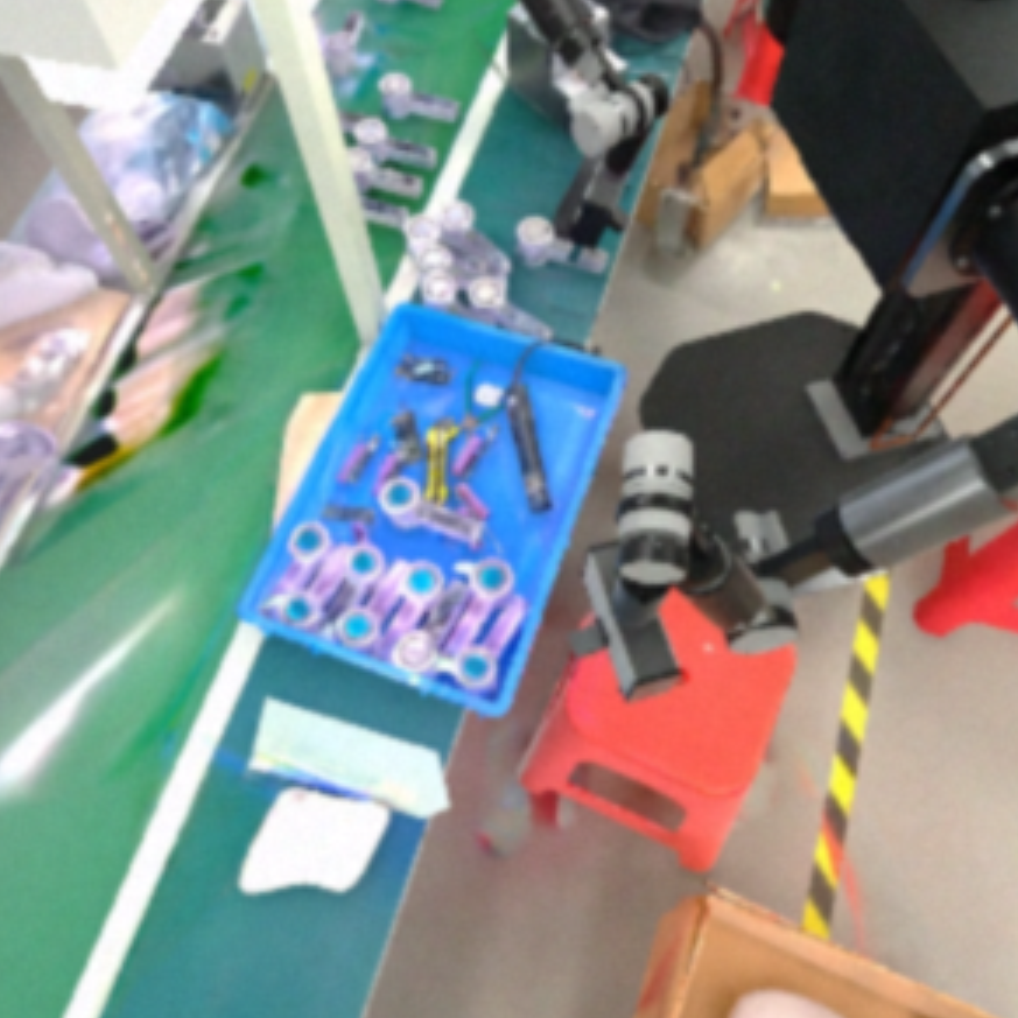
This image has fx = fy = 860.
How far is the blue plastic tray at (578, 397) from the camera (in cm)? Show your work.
Physical size ≈ 37.6 cm
Opposite edges: (319, 450), (566, 547)
Size in the image = √((566 − 319)² + (547 − 450)²) = 265 px
Depth = focal length × physical size / size in the image = 860 × 37.6 / 265 = 122.0 cm
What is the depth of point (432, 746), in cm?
112.1
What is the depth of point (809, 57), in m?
1.010
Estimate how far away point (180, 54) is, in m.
1.576
